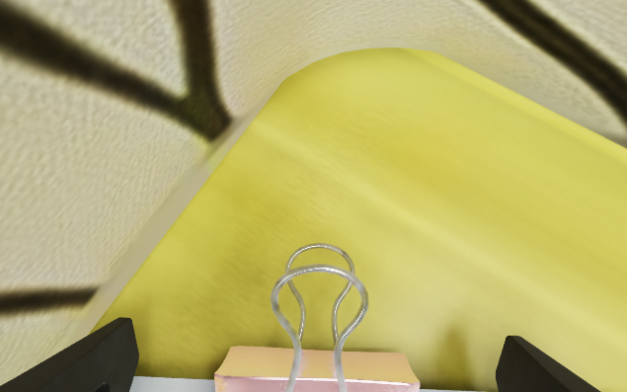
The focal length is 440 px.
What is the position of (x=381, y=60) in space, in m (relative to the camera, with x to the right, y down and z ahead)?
(0.025, -0.049, 0.158)

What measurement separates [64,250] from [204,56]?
0.056m

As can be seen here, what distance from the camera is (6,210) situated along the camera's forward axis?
77mm

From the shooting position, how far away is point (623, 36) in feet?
0.392

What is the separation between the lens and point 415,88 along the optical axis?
0.505ft

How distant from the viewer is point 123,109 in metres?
0.091

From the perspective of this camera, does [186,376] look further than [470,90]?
No

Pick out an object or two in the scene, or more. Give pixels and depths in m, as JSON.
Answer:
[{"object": "pink binder clip", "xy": [281, 364], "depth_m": 0.114}]

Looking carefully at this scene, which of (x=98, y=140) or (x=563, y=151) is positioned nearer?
(x=98, y=140)

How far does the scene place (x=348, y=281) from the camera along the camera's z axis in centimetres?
13.1

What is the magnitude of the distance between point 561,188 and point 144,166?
0.127 metres

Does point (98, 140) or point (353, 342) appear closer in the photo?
point (98, 140)

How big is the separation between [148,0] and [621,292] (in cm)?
14.7

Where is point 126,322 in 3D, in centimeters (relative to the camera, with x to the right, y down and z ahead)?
(-4.4, 3.0, 10.3)

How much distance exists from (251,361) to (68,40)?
8.5 centimetres

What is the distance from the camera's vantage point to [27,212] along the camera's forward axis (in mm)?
82

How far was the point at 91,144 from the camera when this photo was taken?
88mm

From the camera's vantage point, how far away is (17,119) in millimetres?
68
